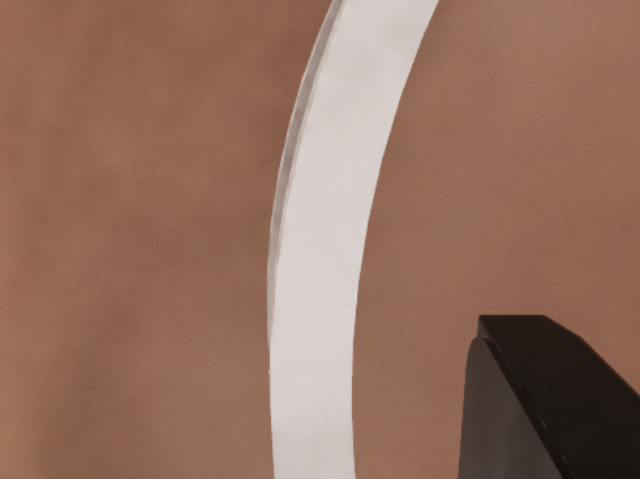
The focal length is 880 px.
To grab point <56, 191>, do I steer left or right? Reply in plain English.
Left, that's it.
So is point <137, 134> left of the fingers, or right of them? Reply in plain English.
Left for point <137, 134>.
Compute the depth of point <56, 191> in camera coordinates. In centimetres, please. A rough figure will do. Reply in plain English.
It's about 23 centimetres away.
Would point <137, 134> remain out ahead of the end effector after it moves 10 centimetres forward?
Yes.
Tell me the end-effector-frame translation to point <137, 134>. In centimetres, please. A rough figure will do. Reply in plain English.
You'd move 2 centimetres to the left, 1 centimetre down and 15 centimetres forward.
